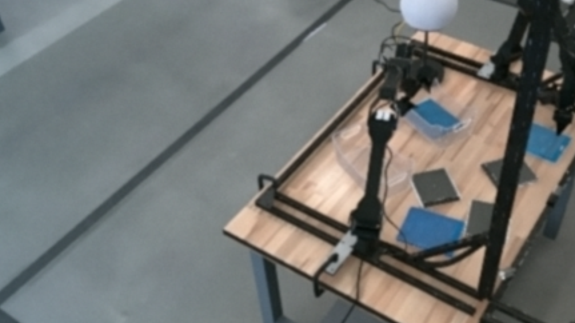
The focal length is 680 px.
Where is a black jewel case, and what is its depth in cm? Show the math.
Position in the image: (430, 184)
Endpoints: (415, 192), (453, 183)
Apparent size = √((453 − 415)² + (192 − 183)²) = 39 px
Physical size ≈ 12.6 cm
Distance from the camera = focal length × physical size / apparent size = 680 × 12.6 / 39 = 219.7 cm
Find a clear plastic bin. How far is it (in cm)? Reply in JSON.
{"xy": [455, 108], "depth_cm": 234.1}
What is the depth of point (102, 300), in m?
2.766
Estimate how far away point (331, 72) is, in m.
3.793
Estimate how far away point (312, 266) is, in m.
1.944
